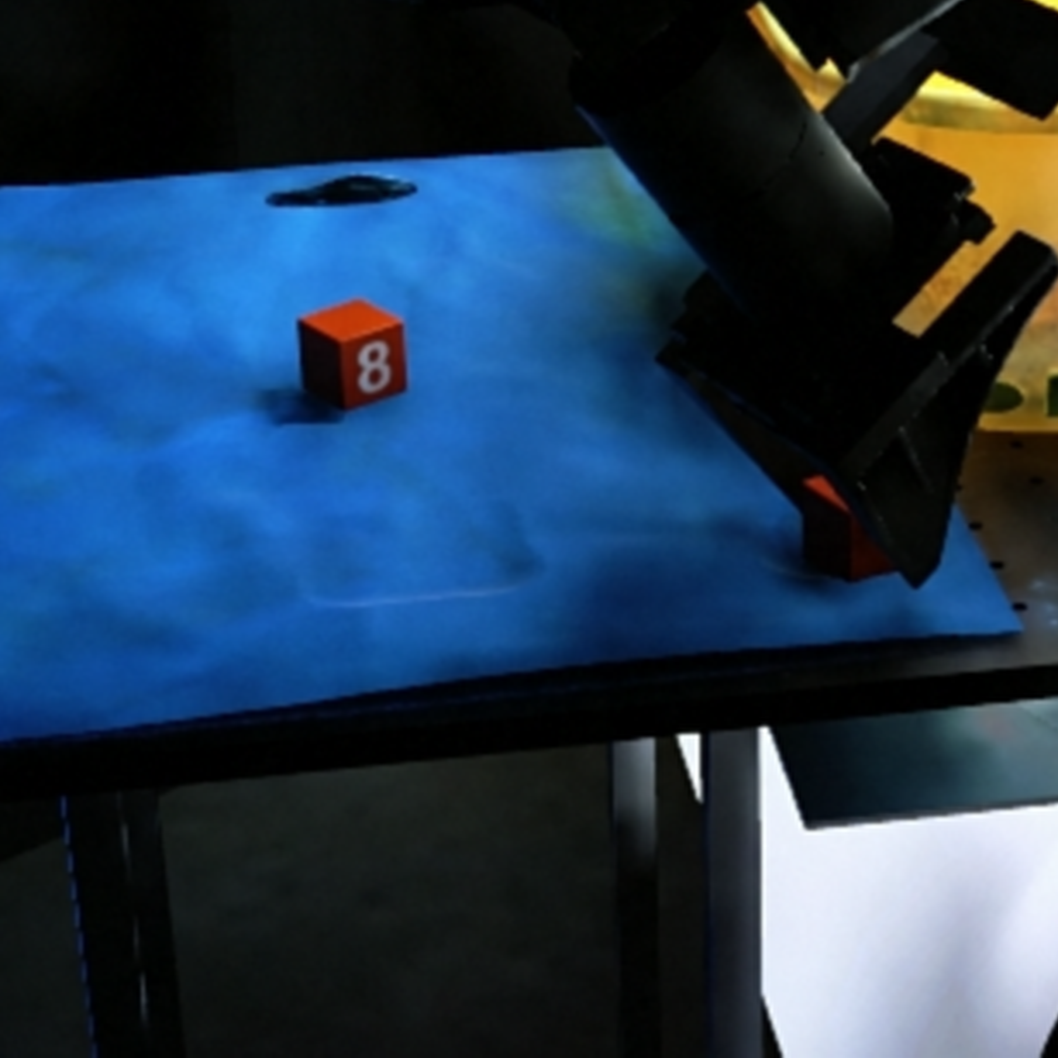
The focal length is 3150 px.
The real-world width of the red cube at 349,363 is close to four centimetres.
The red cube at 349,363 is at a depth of one hundred eighteen centimetres.
